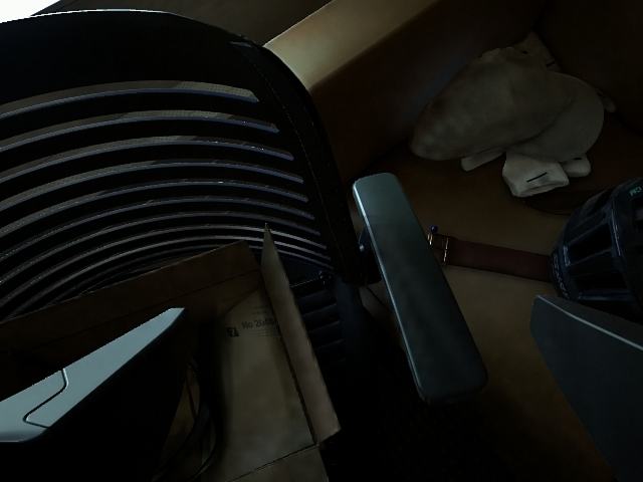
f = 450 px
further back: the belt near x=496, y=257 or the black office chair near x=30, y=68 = The belt.
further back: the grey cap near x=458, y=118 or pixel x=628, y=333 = The grey cap near x=458, y=118.
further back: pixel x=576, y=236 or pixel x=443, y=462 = Pixel x=443, y=462.
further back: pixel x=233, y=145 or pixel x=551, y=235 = Pixel x=551, y=235.
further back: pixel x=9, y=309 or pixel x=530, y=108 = Pixel x=530, y=108.
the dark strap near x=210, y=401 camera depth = 584 mm.
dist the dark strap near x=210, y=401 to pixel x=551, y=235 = 535 mm.
